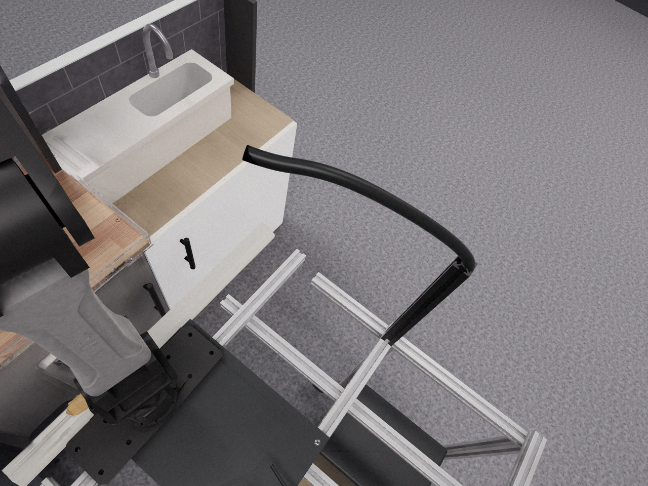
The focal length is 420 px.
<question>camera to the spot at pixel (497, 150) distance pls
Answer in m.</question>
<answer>1.76 m</answer>
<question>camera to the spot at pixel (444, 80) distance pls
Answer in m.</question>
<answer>1.93 m</answer>
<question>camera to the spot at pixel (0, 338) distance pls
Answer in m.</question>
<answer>0.56 m</answer>
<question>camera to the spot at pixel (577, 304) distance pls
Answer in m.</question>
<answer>1.45 m</answer>
